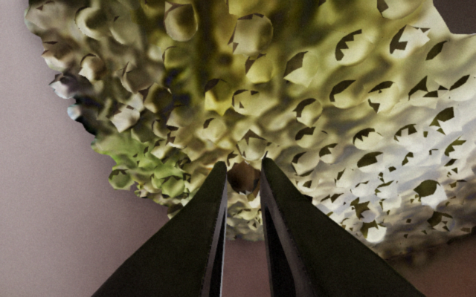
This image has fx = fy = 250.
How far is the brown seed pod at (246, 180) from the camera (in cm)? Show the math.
Real span ≈ 1.2 cm
Edges: (230, 169), (256, 187)
Apparent span = sqrt((256 - 230)^2 + (187 - 169)^2) = 32 px
Depth = focal length * real span / apparent span = 250 * 1.2 / 32 = 9.4 cm
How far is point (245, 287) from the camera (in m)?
0.237
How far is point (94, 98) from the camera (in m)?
0.137
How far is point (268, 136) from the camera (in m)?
0.129
